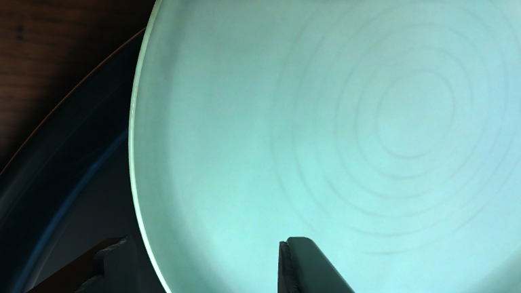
Input: Tell me the horizontal and vertical moves to align the end effector with the surface at (x=365, y=292).
Options: 43 mm to the right, 85 mm up | 43 mm to the right, 85 mm down | 43 mm to the left, 85 mm down | 43 mm to the left, 85 mm up
Output: 43 mm to the right, 85 mm down
Input: Distance of the surface at (x=332, y=150) from the gripper fingertips?
Options: 53 mm | 99 mm | 28 mm
Output: 99 mm
Input: What distance is the surface at (x=365, y=292) from the camera at?
Options: 194 mm | 116 mm
Output: 194 mm
Input: whats the distance to the surface at (x=245, y=116) from the gripper fingers
Options: 173 mm | 354 mm | 84 mm
Output: 84 mm
